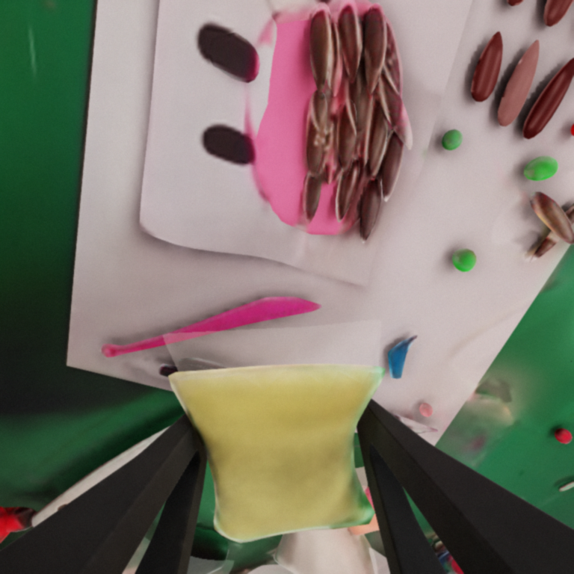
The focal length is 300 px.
### Find the distance between the green bead seen at (463, 258) and the camera.
About 13.2 centimetres

### between the spot at (491, 221) and the spot at (175, 561) which is further from camera
The spot at (491, 221)

### distance the seed shell seen at (525, 78) and the crossed seed shells seen at (556, 214)
About 5.5 centimetres

